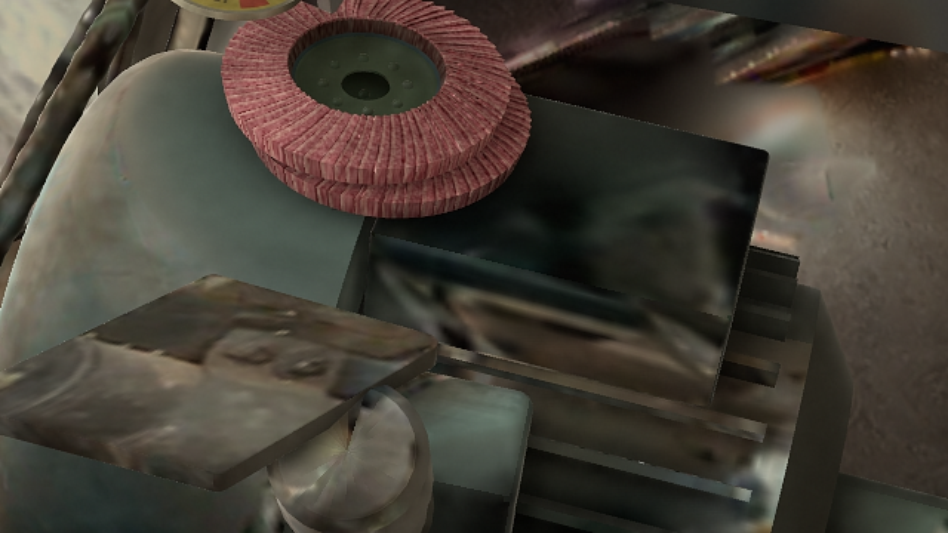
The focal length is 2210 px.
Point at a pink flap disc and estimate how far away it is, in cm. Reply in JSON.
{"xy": [332, 126], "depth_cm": 75.6}
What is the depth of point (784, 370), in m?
0.778
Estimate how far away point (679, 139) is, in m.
0.808
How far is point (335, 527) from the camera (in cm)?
66.0
